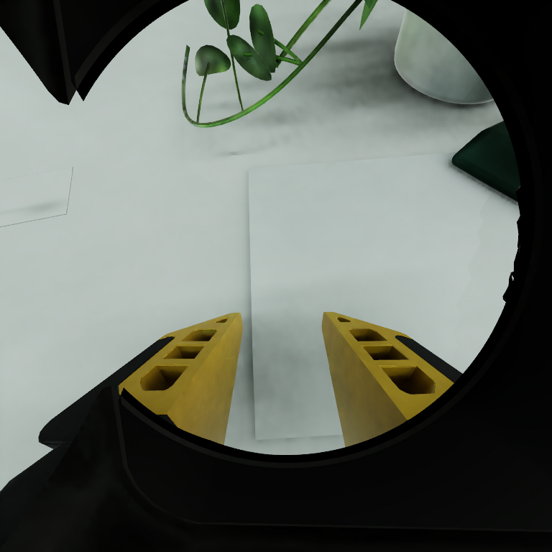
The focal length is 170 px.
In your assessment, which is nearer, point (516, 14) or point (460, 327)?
point (516, 14)

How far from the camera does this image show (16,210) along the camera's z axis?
0.187 m

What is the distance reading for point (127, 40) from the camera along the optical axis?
0.031 feet

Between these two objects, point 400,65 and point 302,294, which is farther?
point 400,65

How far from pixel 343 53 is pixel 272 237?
0.295 m

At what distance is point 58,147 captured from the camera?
0.210 m

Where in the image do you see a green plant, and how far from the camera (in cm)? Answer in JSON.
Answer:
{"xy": [217, 61], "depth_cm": 17.6}

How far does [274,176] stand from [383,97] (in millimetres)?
178

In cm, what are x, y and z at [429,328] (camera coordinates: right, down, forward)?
(12.4, 4.2, 14.0)

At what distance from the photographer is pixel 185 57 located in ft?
0.632

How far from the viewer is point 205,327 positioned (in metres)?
0.080

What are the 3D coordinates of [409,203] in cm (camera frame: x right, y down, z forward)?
(13.2, -7.2, 17.2)

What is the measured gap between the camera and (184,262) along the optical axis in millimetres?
165

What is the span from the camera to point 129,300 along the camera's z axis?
15.7cm

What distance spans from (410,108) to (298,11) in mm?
253

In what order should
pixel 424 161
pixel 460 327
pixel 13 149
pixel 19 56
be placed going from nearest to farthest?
pixel 460 327
pixel 424 161
pixel 13 149
pixel 19 56

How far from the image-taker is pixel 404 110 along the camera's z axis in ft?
0.680

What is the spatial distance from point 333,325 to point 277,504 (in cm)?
7.4
